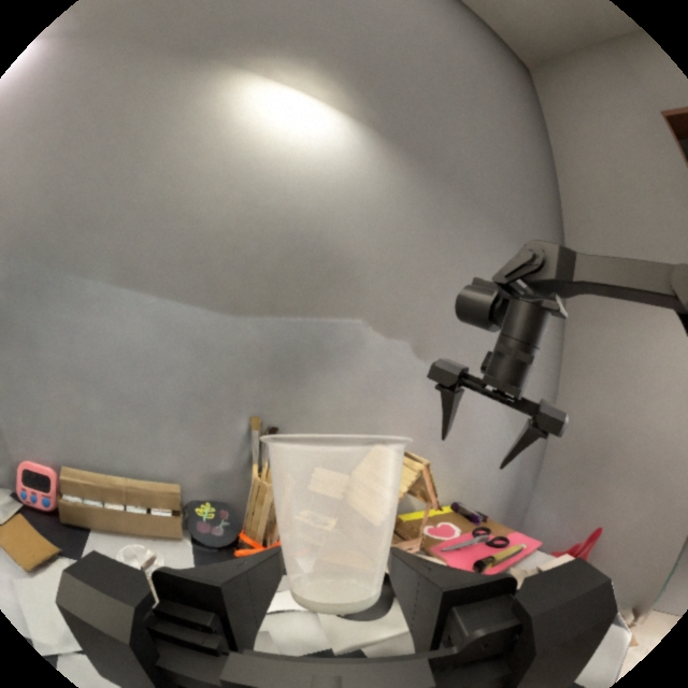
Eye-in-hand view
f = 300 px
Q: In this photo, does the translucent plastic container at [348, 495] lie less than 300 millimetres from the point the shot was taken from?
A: yes
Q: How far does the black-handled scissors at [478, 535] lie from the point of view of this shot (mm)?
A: Approximately 441 millimetres.
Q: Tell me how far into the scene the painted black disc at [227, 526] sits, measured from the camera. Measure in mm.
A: It's 345 millimetres away.
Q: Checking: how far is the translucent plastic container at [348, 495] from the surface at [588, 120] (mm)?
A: Around 1866 millimetres.
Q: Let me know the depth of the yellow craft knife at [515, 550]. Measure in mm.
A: Depth: 370 millimetres.
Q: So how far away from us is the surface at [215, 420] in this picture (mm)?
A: Roughly 371 millimetres.
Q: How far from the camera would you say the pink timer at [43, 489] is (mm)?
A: Somewhere near 212 millimetres.
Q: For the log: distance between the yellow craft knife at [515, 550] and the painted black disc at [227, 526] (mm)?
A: Around 472 millimetres.
